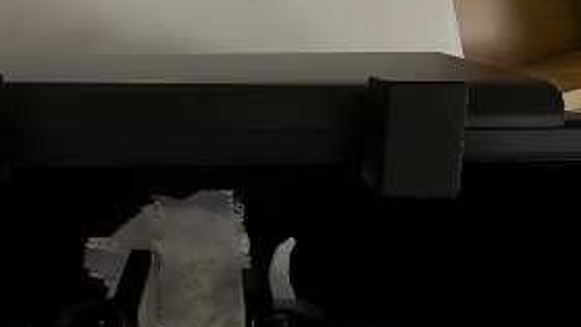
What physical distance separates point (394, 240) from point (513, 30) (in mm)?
266

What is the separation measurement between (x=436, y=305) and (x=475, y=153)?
0.424 ft

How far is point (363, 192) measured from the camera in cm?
25.6

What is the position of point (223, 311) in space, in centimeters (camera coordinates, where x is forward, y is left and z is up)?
(15.3, 2.0, -4.2)

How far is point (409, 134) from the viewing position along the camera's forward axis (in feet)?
0.234

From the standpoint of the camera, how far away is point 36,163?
0.230 ft

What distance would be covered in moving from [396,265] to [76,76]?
0.177m

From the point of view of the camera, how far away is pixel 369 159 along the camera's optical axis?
0.250 ft

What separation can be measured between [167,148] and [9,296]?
19.0cm

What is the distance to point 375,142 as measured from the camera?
74 mm

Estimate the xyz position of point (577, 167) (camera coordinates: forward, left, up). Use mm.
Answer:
(118, -57, 0)

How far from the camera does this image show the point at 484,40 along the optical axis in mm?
423

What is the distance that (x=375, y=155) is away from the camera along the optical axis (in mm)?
74

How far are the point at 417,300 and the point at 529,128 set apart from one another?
14.3 centimetres

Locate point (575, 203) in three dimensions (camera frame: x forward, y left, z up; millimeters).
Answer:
(129, -62, -8)

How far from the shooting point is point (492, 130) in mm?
80

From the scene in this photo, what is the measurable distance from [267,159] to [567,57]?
0.416m

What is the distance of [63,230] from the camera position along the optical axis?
9.29 inches
